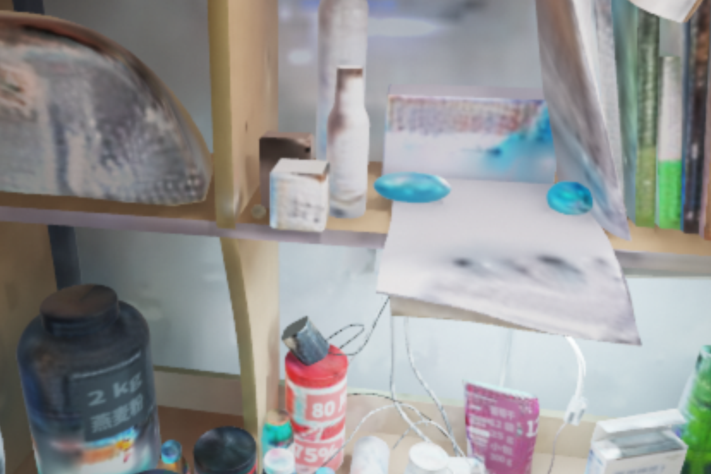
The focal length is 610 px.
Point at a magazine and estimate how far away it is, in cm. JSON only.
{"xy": [464, 270], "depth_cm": 54.8}
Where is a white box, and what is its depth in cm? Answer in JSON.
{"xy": [299, 181], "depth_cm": 60.2}
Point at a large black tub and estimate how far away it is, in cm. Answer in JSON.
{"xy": [78, 454], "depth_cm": 82.9}
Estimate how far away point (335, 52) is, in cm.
68.4
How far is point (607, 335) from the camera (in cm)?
50.6
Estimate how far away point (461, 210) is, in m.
0.65
